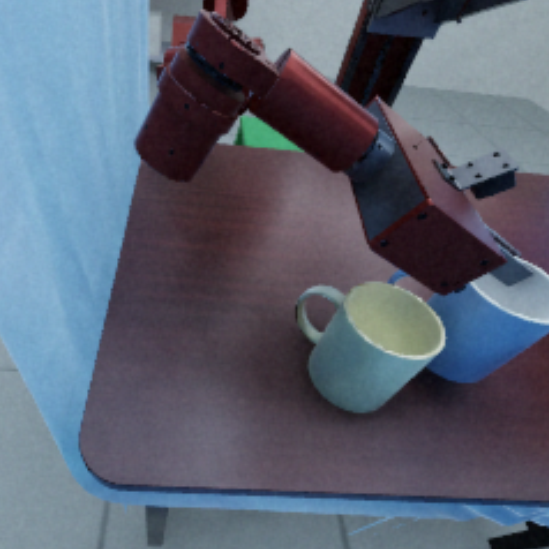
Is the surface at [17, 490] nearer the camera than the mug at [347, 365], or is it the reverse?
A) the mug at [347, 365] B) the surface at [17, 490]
A
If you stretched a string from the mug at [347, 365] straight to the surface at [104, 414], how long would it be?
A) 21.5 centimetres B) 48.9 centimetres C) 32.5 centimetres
A
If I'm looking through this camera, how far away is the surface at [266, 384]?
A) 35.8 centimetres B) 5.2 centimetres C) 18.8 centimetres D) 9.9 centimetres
A
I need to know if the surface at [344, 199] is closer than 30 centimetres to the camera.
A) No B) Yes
A
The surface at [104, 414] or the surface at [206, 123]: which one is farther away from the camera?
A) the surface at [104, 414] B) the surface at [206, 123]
A
